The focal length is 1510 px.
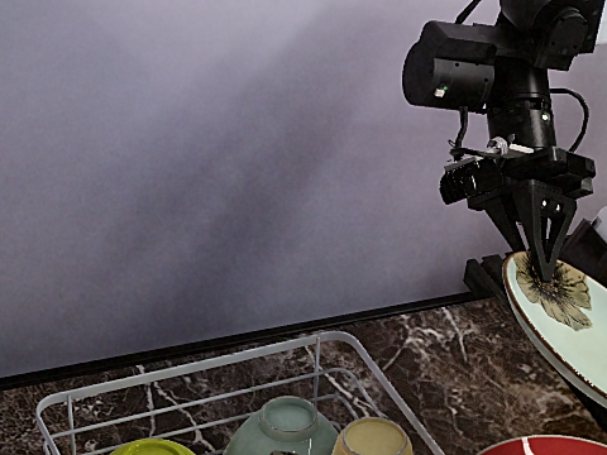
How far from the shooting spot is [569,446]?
1440 mm

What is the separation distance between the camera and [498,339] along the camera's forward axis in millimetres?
1611

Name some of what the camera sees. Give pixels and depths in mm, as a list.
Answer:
- white wire dish rack (420,430): 1306 mm

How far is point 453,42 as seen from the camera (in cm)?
127.5

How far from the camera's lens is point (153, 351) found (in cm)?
161.8

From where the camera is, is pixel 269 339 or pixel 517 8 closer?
pixel 517 8

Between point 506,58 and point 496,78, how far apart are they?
0.064 feet

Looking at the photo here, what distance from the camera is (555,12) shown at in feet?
4.168

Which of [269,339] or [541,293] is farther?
[269,339]

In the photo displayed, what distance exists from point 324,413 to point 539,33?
444 mm

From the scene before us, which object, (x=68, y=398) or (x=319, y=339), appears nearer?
(x=68, y=398)

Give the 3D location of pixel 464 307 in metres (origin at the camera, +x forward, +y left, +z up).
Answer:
(1.655, -0.176, -0.088)

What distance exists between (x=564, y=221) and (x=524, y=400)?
0.950ft

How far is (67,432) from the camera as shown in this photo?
1324 millimetres

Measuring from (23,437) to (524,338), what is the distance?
53.9 cm

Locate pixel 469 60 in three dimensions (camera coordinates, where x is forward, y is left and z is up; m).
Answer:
(1.290, -0.141, 0.142)

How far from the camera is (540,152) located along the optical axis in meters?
1.269

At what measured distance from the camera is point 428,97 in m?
1.287
